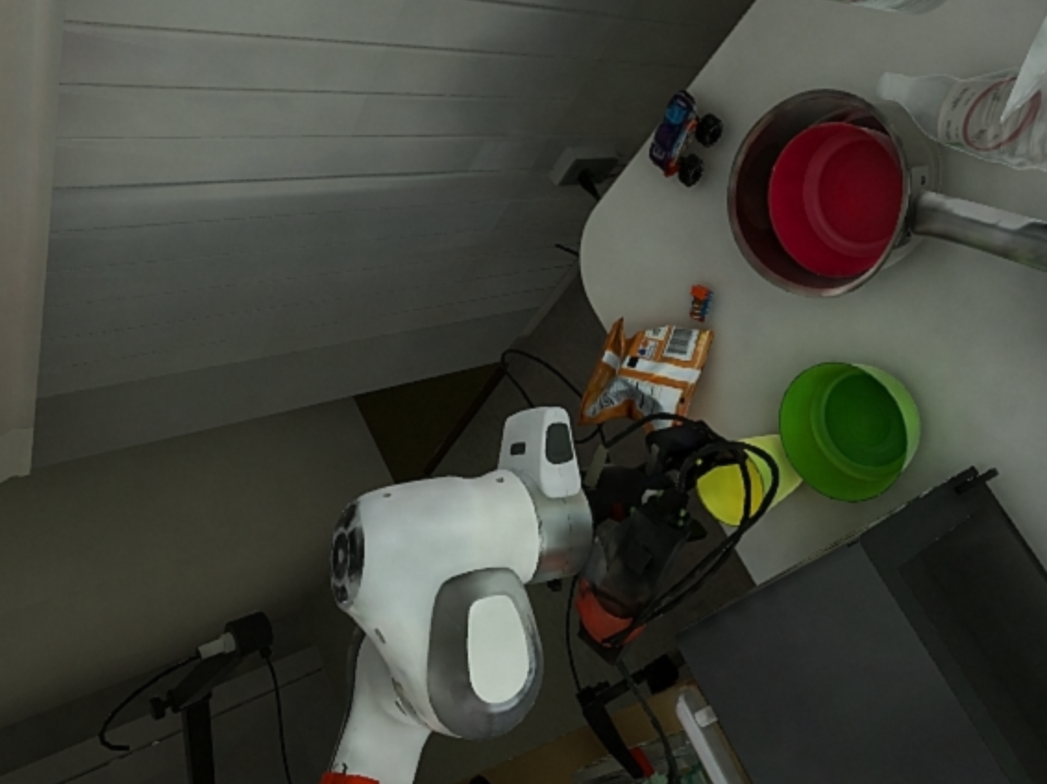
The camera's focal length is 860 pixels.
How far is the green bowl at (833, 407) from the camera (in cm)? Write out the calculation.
True size ≈ 11.9 cm
Edges: (779, 432), (919, 432)
Size in the image = 919 - 779 = 140 px
Distance from the camera = focal length · true size / size in the image = 860 · 11.9 / 140 = 73.1 cm
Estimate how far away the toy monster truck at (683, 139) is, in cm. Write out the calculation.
True size ≈ 6.4 cm
Edges: (666, 177), (696, 114)
Size in the image = √((696 - 666)² + (177 - 114)²) = 70 px
Distance from the camera = focal length · true size / size in the image = 860 · 6.4 / 70 = 78.6 cm
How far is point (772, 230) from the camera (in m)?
0.732
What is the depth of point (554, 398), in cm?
222.5
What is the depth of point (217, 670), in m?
0.799
